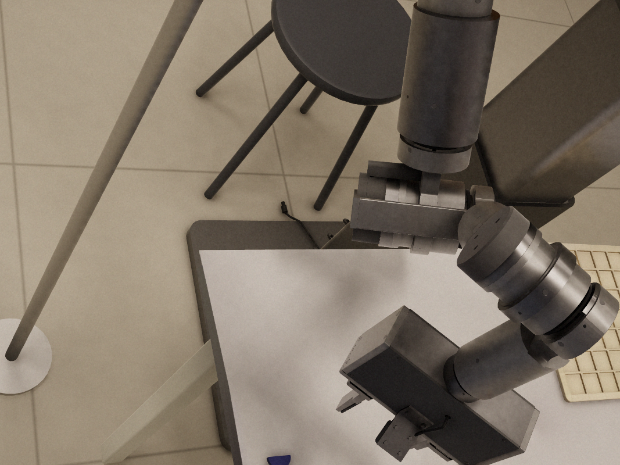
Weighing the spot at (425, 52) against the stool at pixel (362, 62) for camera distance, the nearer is the spot at (425, 52).
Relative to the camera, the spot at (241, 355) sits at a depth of 0.9 m.
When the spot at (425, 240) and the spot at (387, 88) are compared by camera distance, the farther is the spot at (387, 88).
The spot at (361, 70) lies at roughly 1.6 m from the camera.
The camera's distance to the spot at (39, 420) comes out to 1.5 m.
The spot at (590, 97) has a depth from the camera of 1.0 m.
